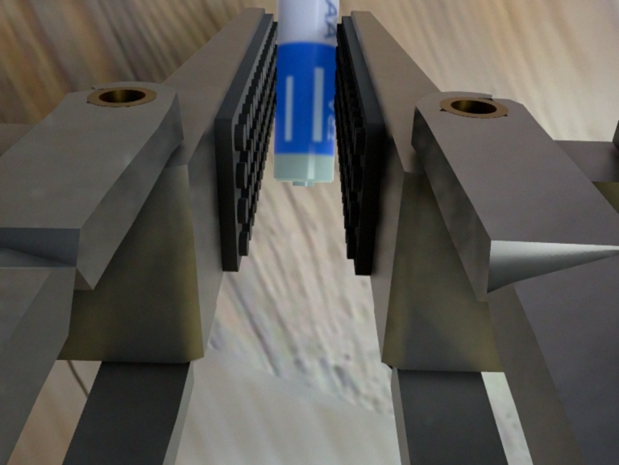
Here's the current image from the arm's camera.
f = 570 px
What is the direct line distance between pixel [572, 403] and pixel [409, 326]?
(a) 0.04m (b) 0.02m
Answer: a
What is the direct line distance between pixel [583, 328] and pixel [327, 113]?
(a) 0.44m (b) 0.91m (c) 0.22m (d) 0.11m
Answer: d
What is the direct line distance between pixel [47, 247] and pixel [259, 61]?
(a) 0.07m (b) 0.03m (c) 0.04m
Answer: a
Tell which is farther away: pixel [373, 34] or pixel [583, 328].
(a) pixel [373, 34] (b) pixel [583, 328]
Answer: a
